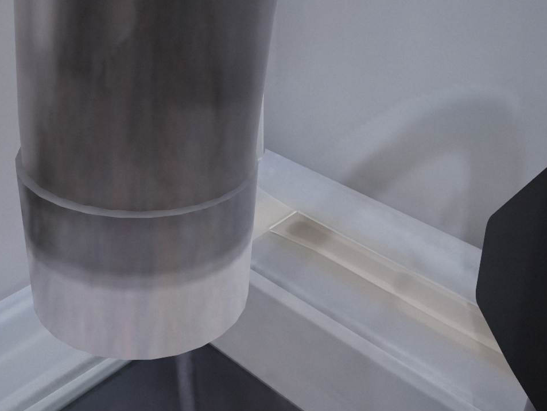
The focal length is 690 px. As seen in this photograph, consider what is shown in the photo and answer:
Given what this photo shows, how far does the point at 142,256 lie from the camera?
6.0cm

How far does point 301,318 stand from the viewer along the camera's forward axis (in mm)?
451

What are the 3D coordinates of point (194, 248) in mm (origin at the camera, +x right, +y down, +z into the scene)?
(-7, 4, 62)

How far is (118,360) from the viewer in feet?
1.375

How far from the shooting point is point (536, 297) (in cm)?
6.9

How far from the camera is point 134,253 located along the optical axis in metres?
0.060

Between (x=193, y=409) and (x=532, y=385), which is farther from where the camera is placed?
(x=193, y=409)

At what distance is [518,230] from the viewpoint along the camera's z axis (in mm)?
74

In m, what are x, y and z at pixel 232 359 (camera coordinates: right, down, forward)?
(-0.026, 0.095, 0.422)

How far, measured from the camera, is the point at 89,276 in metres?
0.061

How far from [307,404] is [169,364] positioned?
0.105 meters

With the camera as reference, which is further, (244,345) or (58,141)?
(244,345)

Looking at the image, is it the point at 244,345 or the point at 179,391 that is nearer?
the point at 244,345

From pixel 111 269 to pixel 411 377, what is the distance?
37.6cm

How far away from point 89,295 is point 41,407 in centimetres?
36.2

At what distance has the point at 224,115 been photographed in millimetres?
58
